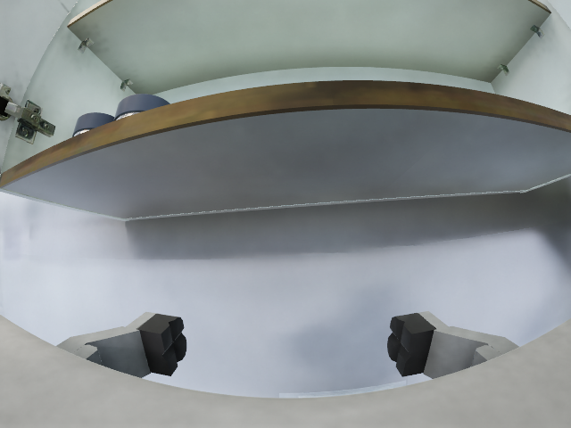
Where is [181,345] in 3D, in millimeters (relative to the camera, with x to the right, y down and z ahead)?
(-39, 49, 78)

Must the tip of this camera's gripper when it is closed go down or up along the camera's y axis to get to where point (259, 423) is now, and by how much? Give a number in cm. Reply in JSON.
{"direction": "up", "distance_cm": 1.6}

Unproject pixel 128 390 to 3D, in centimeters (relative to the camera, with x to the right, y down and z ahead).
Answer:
(-2.6, 2.9, 2.8)

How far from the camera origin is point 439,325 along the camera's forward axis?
0.065m

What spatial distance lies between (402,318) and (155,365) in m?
0.086

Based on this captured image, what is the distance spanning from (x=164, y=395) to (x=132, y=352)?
4.5cm

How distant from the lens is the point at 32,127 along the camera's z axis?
20.2cm

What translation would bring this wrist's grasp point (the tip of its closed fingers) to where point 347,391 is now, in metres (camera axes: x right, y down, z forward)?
(0.114, 0.282, 0.284)

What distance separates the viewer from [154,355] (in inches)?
2.58

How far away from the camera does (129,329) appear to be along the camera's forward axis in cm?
6.4

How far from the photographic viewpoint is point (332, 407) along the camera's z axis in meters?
0.030

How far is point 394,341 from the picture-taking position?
0.076 m

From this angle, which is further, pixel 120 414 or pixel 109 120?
pixel 109 120

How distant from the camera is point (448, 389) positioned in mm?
28

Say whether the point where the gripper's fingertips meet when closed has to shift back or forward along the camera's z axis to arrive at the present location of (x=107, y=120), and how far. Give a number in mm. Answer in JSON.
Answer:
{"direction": "forward", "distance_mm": 195}

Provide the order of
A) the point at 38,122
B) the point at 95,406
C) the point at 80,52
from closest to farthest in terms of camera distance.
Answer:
the point at 95,406 < the point at 38,122 < the point at 80,52

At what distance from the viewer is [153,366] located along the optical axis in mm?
66

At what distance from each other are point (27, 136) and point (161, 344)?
0.375 meters

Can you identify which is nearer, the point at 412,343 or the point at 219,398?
the point at 219,398

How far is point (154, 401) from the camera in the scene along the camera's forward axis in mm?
27

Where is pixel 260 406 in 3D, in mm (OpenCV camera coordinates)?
(-4, 30, 30)

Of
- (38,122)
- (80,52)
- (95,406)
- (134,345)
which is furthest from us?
(80,52)

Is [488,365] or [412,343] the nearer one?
[488,365]

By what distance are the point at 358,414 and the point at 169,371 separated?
0.221ft

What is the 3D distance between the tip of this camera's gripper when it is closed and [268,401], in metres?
0.054

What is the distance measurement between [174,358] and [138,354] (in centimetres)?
1.3
